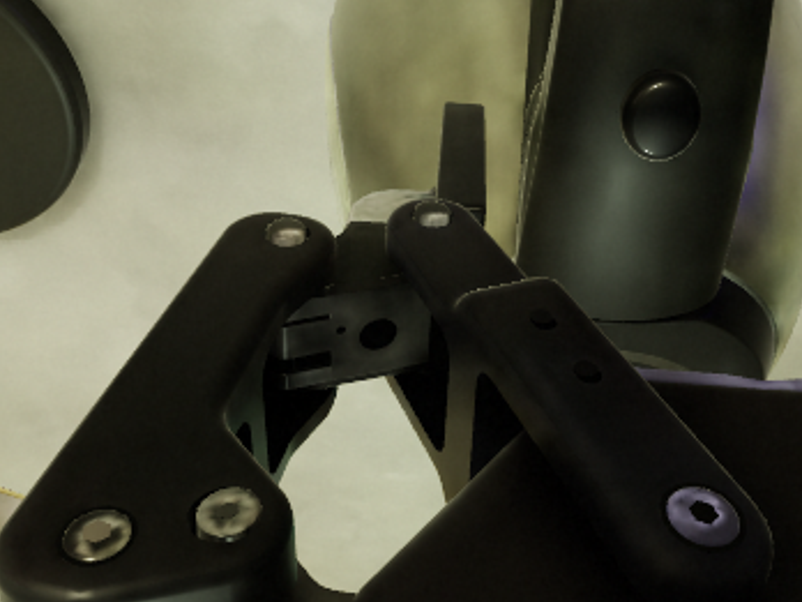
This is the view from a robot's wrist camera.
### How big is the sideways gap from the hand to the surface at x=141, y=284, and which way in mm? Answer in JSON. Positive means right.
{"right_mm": -209}

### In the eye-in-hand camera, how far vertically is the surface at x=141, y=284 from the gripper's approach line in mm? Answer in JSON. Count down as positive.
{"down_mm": 200}

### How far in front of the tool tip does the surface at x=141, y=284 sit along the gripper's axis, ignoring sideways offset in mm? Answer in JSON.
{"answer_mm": 242}

